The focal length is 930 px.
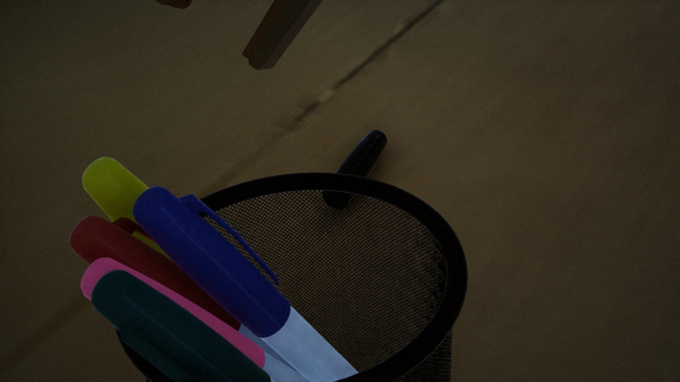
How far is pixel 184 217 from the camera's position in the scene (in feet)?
0.742

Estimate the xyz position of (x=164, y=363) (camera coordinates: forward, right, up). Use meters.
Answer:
(0.208, -0.039, -0.039)

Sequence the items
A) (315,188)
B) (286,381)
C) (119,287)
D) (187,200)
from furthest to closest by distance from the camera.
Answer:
(315,188)
(286,381)
(187,200)
(119,287)

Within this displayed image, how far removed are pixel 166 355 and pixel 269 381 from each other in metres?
0.033

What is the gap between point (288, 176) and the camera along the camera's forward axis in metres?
0.277

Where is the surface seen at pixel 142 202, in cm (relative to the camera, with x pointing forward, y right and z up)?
(22.4, -4.8, -0.3)

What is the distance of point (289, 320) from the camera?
0.254 meters

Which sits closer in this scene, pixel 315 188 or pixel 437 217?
pixel 437 217

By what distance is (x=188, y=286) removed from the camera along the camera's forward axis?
0.793 feet

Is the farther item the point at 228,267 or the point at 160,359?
the point at 228,267

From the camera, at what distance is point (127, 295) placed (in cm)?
20.1

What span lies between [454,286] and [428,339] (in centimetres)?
1.9

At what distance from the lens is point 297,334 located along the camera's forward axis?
0.256 metres

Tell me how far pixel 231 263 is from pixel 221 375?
0.030 m

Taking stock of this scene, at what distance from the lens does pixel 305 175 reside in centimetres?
27.6

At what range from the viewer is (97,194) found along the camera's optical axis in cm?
23.1

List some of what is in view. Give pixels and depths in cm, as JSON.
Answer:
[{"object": "black mesh pen holder", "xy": [436, 343], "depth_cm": 21.9}, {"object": "green cap", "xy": [144, 328], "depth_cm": 20.5}, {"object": "blue cap", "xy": [198, 243], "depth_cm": 22.9}, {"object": "black cap", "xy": [365, 150], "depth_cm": 44.4}]
